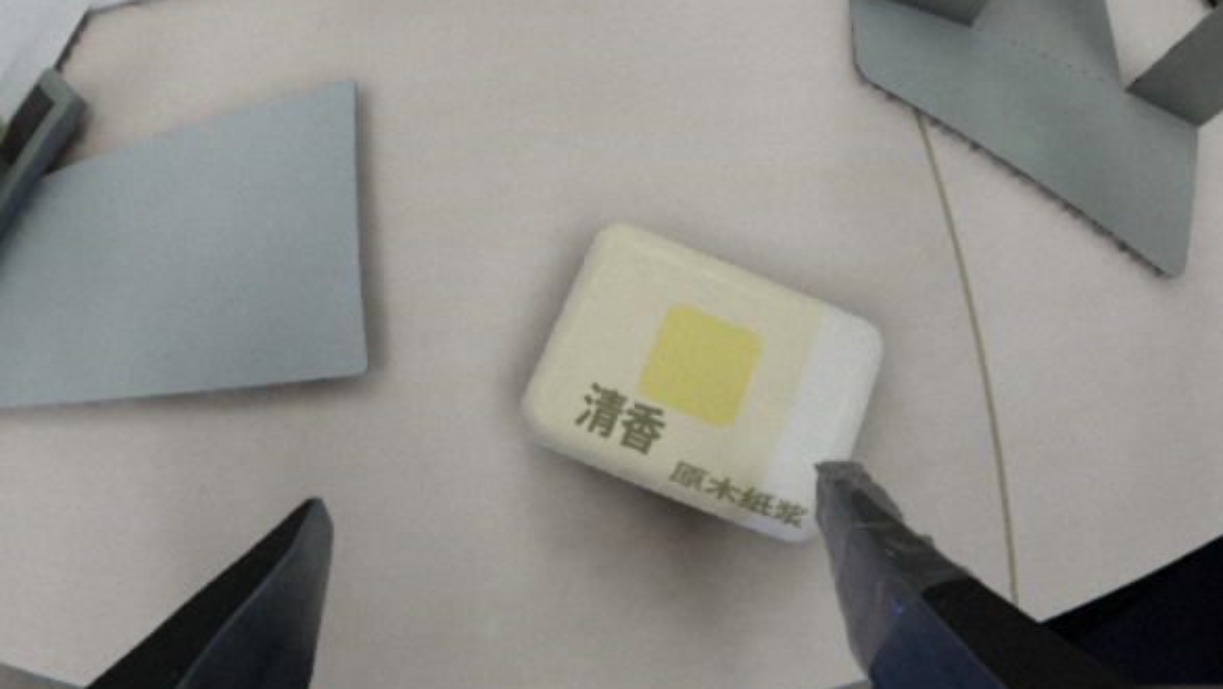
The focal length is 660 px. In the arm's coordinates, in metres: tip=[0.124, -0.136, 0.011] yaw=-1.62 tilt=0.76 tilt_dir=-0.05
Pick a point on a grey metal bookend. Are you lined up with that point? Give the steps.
Grey metal bookend: at (973, 36)
Spot straight below the gripper: (586, 501)
Error right in the image ≈ 0.137 m
Error up in the image ≈ 0.133 m
Image right, in the arm's axes = (cos(yaw), sin(yaw)) = (cos(-1.62), sin(-1.62)) = (-0.049, -0.999)
Image up, in the arm's axes = (-sin(yaw), cos(yaw)) = (0.999, -0.049)
Move = error right * image right + error up * image up = 0.137 * (-0.049, -0.999) + 0.133 * (0.999, -0.049) = (0.126, -0.143) m
Goal = tip + move = (0.124, -0.136) + (0.126, -0.143) = (0.250, -0.279) m
Distance to move = sqrt(0.126^2 + (-0.143)^2) = 0.191 m
Lined up (within 0.02 m)? 0.191 >= 0.02, so no
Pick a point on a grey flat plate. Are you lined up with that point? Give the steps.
Grey flat plate: at (251, 222)
Spot straight below the gripper: (586, 501)
Error right in the image ≈ -0.091 m
Error up in the image ≈ 0.077 m
Image right, in the arm's axes = (cos(yaw), sin(yaw)) = (cos(-1.62), sin(-1.62)) = (-0.049, -0.999)
Image up, in the arm's axes = (-sin(yaw), cos(yaw)) = (0.999, -0.049)
Move = error right * image right + error up * image up = -0.091 * (-0.049, -0.999) + 0.077 * (0.999, -0.049) = (0.081, 0.087) m
Goal = tip + move = (0.124, -0.136) + (0.081, 0.087) = (0.205, -0.049) m
Distance to move = sqrt(0.081^2 + 0.087^2) = 0.119 m
Lined up (within 0.02 m)? 0.119 >= 0.02, so no
